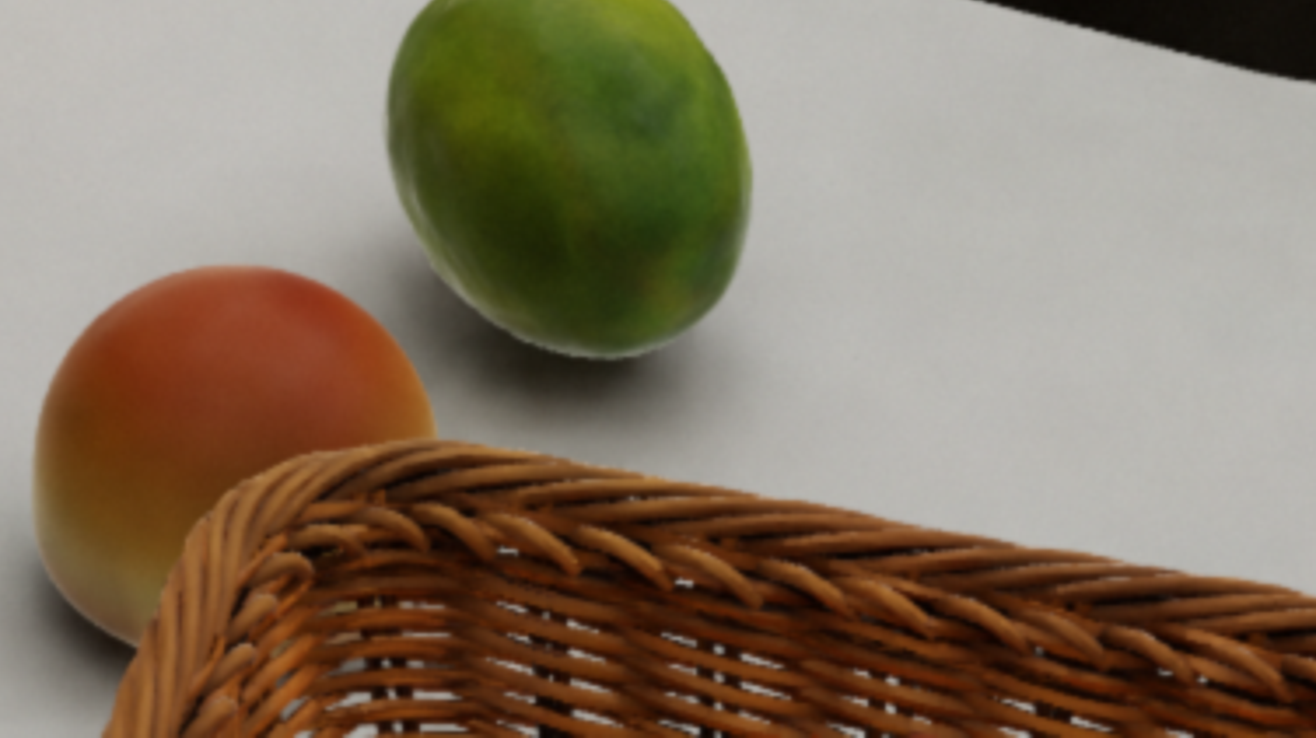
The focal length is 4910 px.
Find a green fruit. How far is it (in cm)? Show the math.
Position in the image: (572, 71)
Endpoints: (415, 233), (727, 77)
Size in the image = √((727 − 415)² + (233 − 77)²) = 349 px
Physical size ≈ 6.3 cm
Depth = focal length × physical size / size in the image = 4910 × 6.3 / 349 = 88.6 cm
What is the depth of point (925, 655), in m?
0.72
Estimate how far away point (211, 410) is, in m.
0.78
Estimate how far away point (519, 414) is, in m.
0.87
